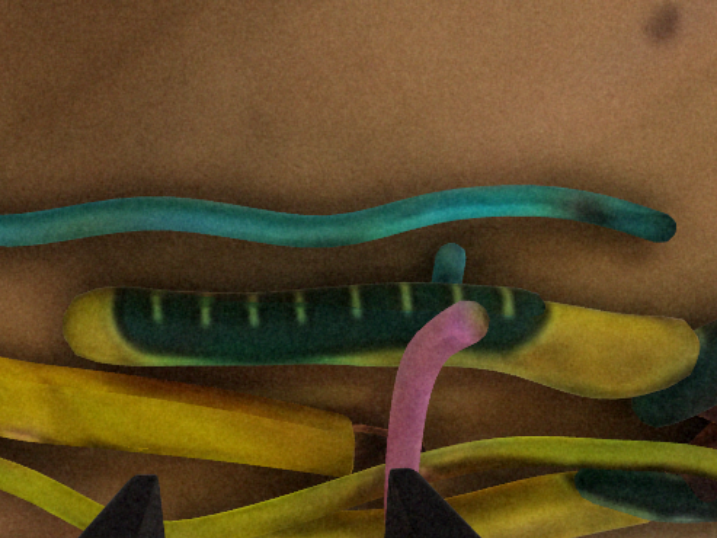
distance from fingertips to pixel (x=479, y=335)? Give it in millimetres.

46

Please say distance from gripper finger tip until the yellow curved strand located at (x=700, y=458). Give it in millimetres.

120

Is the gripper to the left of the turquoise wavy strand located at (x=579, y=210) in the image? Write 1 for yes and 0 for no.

1

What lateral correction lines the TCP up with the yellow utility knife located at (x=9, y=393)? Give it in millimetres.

55 to the left

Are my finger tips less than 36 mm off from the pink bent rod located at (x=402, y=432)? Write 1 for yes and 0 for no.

0

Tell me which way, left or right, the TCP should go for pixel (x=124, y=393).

left

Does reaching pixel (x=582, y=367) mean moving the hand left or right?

right

